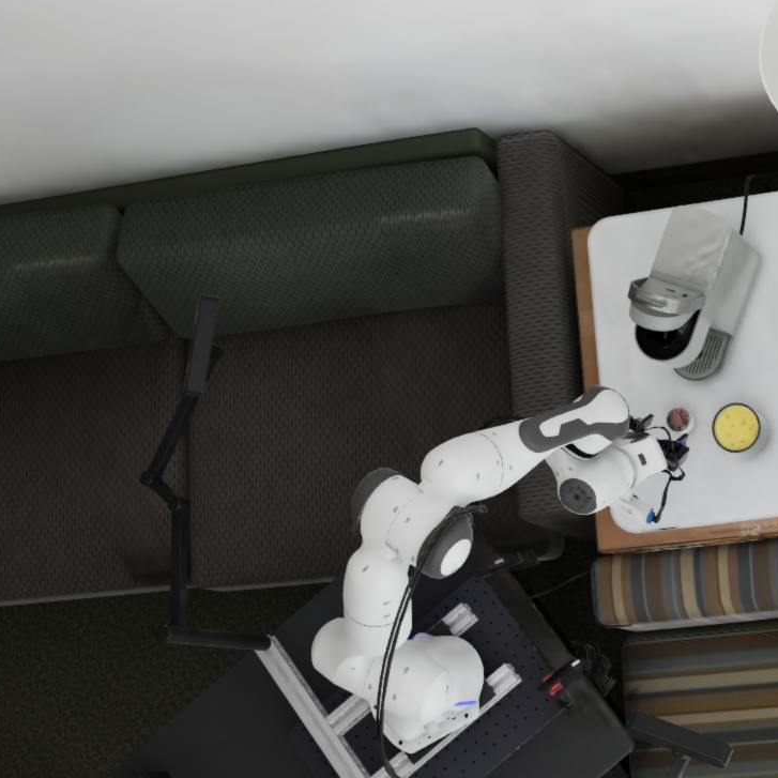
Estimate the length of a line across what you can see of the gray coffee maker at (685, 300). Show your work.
Physical size ≈ 28.3 cm
Edges: (662, 365), (716, 215)
Size in the image = √((716 - 662)² + (365 - 215)²) = 159 px
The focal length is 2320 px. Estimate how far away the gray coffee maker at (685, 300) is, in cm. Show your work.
Depth = focal length · physical size / size in the image = 2320 · 28.3 / 159 = 412.9 cm
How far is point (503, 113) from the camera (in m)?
4.559
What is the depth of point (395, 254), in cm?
454.1
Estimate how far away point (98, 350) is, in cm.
496.6
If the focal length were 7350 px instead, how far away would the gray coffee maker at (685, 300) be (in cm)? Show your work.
Depth = focal length · physical size / size in the image = 7350 · 28.3 / 159 = 1308.2 cm
